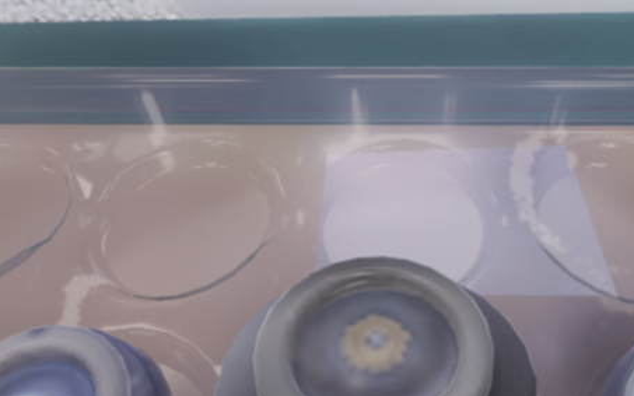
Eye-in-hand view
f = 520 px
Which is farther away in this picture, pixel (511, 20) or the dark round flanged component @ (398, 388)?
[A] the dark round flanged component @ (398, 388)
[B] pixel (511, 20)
B
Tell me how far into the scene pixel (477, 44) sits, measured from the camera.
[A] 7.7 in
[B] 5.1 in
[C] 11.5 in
A
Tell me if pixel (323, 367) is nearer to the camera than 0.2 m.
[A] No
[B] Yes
B
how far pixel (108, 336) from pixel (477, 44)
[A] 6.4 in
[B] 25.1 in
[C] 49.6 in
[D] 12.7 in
A
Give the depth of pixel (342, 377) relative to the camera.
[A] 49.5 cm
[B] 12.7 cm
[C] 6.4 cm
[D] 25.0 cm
C
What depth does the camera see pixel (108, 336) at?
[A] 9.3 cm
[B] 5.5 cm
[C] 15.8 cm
A
